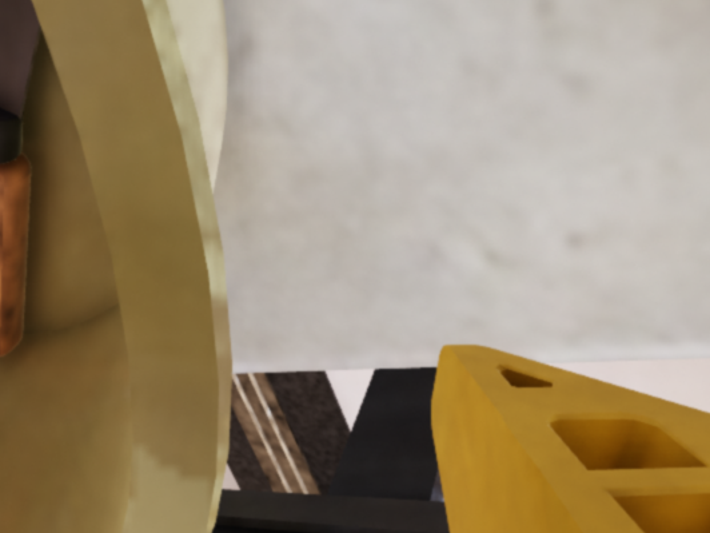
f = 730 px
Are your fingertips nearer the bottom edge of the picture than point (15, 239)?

yes

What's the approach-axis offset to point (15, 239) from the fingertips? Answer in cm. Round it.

12 centimetres

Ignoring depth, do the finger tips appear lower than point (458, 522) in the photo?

no

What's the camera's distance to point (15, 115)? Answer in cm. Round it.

21 centimetres

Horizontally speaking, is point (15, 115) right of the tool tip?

no

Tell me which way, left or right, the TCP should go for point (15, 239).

left

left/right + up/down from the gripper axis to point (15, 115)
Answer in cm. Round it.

left by 6 centimetres / down by 2 centimetres

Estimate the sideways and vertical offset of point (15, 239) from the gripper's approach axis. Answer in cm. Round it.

left by 7 centimetres / down by 6 centimetres

